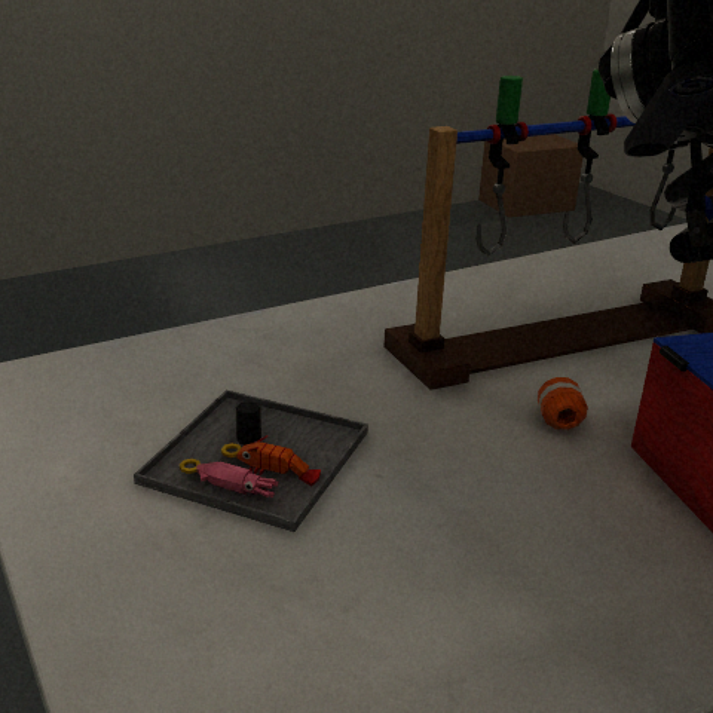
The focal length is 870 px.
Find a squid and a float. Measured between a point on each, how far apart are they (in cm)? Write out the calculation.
Squid: at (253, 482), depth ~ 56.4 cm
Float: at (553, 395), depth ~ 63.8 cm
Gap across the image ~ 22.3 cm
Depth gap = 63.8 - 56.4 = 7.4 cm
Total distance = sqrt(gap across the image**2 + depth gap**2) = sqrt(22.3**2 + 7.4**2) = 23.5 cm
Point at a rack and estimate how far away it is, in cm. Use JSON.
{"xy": [594, 330], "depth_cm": 79.4}
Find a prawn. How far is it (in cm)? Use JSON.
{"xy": [257, 458], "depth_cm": 59.1}
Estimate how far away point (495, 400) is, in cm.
68.9
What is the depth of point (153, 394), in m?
0.696
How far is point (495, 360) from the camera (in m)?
0.741
